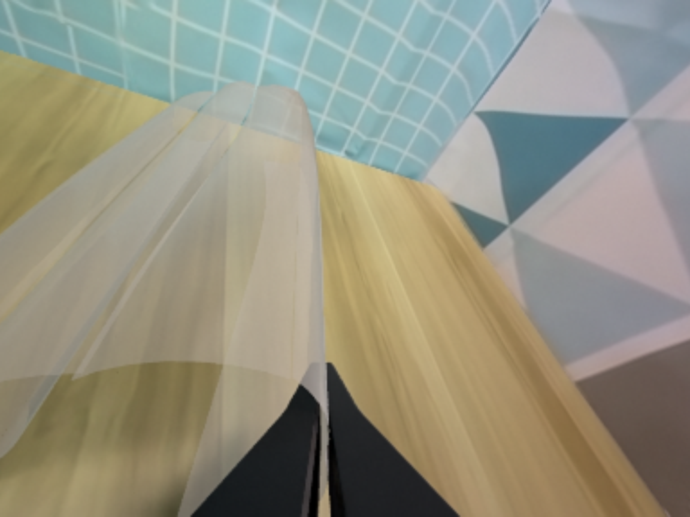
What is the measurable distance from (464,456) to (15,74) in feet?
1.590

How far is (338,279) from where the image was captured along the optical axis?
273mm

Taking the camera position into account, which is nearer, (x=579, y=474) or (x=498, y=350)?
(x=579, y=474)

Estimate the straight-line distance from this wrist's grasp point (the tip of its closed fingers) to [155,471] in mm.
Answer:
98

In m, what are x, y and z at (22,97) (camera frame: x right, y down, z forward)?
(-0.274, -0.137, 0.234)

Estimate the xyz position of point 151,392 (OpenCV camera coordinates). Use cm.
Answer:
(-10.1, 7.0, 15.0)

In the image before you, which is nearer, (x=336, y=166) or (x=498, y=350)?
(x=498, y=350)

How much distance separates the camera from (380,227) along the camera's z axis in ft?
1.199

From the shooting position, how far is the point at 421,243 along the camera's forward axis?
0.386m

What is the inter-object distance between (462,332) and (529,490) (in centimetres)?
12.3

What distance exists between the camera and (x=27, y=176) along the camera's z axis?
0.192 metres

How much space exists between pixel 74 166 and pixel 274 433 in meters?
0.268

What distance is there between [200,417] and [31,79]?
33.8cm

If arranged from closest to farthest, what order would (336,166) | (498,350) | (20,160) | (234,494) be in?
(234,494) < (20,160) < (498,350) < (336,166)

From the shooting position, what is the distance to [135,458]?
5.16 inches

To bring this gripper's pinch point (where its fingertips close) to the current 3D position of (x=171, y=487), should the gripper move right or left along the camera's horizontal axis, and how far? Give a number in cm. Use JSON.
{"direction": "left", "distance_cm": 7.0}

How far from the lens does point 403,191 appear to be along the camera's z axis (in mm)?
466

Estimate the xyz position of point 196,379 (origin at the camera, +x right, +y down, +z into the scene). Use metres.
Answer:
(-0.084, 0.068, 0.164)

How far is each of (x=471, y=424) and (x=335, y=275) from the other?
157mm

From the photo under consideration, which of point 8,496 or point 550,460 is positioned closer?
point 8,496

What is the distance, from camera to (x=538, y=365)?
330mm

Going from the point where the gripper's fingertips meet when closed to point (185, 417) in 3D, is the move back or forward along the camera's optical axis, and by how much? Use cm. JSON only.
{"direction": "forward", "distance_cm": 4.0}

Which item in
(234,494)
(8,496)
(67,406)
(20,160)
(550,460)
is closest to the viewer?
(234,494)

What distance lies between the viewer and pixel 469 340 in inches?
11.97

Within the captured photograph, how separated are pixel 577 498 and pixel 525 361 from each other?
0.112 m

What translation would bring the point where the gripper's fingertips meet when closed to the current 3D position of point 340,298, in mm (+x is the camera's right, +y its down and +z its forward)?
(4, -9, 147)

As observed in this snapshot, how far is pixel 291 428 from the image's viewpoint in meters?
0.066
